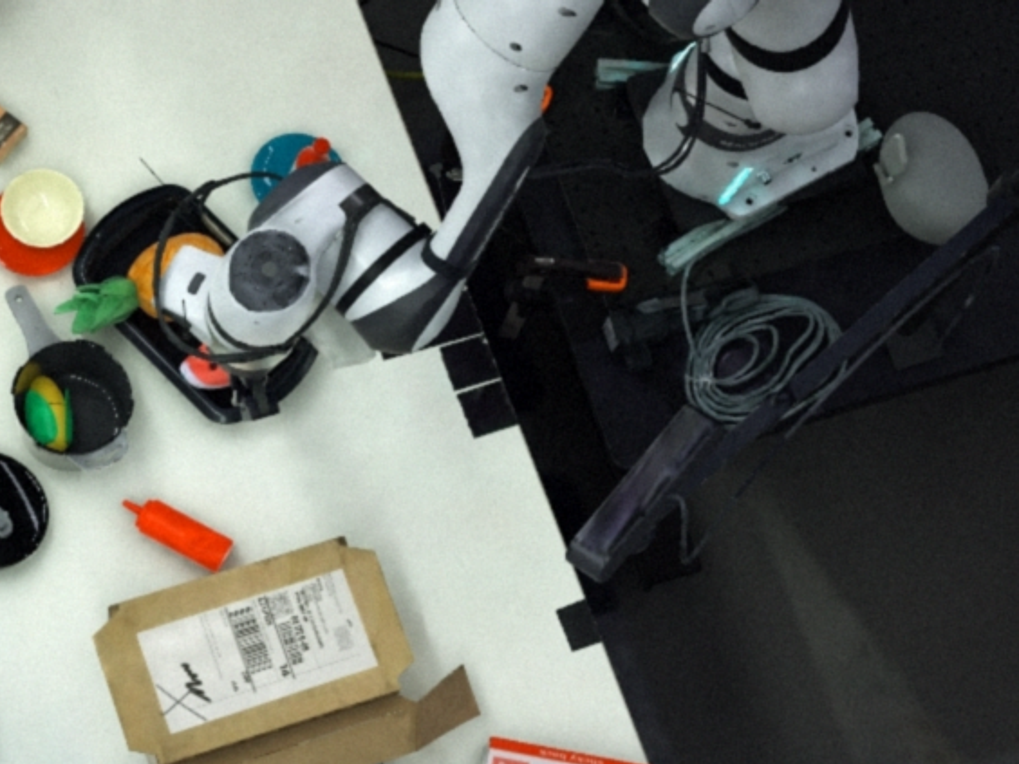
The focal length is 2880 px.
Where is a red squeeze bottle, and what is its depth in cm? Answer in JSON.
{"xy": [188, 535], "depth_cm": 278.2}
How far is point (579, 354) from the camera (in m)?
2.919
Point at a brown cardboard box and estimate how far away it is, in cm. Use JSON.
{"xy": [237, 694], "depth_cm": 265.6}
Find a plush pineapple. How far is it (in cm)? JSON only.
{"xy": [140, 279], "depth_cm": 282.2}
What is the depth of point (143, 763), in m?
2.748
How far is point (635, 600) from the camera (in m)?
3.659
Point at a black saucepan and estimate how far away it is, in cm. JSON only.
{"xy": [91, 363], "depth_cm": 282.0}
